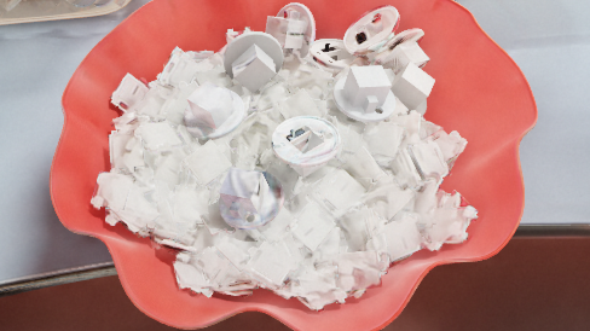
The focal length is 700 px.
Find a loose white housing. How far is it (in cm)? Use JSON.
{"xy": [305, 138], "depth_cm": 33.8}
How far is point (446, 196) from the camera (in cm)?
33.1
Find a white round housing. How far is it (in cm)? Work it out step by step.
Location: (379, 33)
Endpoints: (351, 53), (392, 6)
Size in the image = sqrt((392 - 351)^2 + (53 - 6)^2) = 62 px
Physical size ≈ 3.4 cm
Distance from the camera = focal length * physical size / size in the image = 700 * 3.4 / 62 = 38.4 cm
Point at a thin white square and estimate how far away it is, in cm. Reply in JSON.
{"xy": [214, 220], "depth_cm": 33.8}
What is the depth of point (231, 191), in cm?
32.5
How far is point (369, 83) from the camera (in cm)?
34.1
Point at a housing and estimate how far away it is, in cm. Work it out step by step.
Location: (258, 54)
Endpoints: (233, 39), (272, 78)
Size in the image = sqrt((272 - 233)^2 + (78 - 39)^2) = 55 px
Physical size ≈ 2.9 cm
Distance from the camera = focal length * physical size / size in the image = 700 * 2.9 / 55 = 36.9 cm
